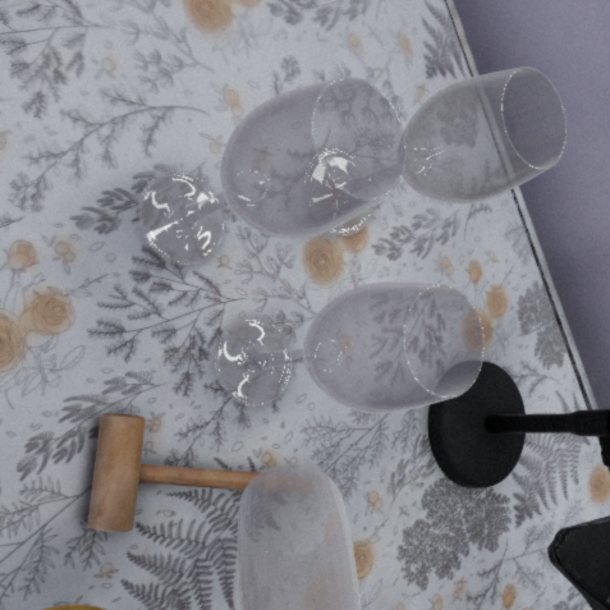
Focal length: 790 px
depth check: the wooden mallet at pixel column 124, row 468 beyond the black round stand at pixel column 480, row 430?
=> No.
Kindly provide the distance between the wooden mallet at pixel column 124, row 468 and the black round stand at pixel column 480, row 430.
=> 33.3 centimetres.
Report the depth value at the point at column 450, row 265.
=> 71.7 centimetres.
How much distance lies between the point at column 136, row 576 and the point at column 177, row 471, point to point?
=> 7.5 centimetres.
